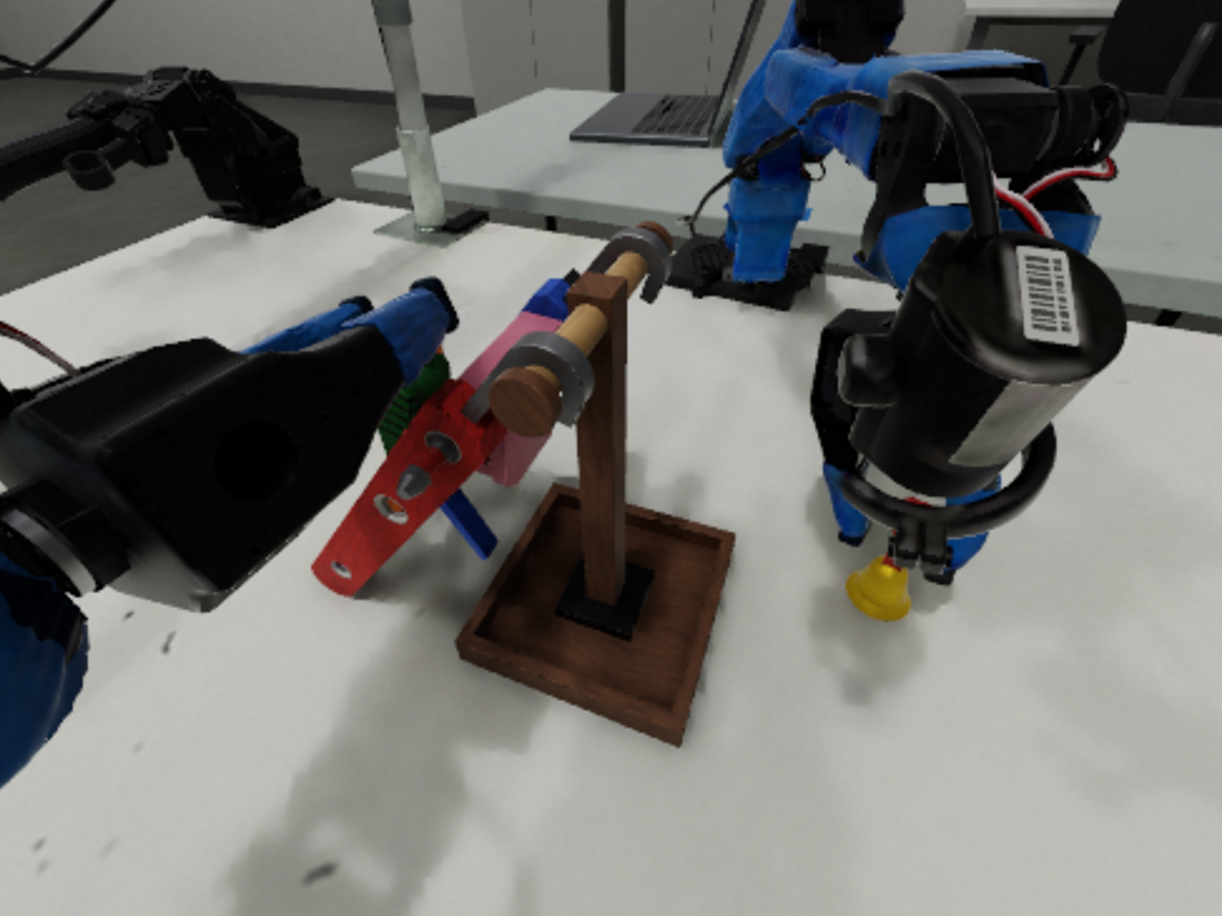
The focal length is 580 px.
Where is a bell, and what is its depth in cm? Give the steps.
Position in the image: (871, 583)
Opposite edges: (869, 565), (896, 619)
Apparent span = sqrt((896 - 869)^2 + (619 - 565)^2) = 60 px
True span ≈ 2.8 cm
Distance from the camera = focal length * true span / apparent span = 580 * 2.8 / 60 = 27.1 cm
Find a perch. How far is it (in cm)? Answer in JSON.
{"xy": [631, 618], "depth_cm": 25.5}
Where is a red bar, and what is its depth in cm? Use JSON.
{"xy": [370, 550], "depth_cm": 23.7}
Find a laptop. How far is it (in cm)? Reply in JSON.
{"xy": [691, 124], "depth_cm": 91.2}
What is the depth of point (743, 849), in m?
0.20
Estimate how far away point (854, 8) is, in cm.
28.3
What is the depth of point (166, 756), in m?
0.23
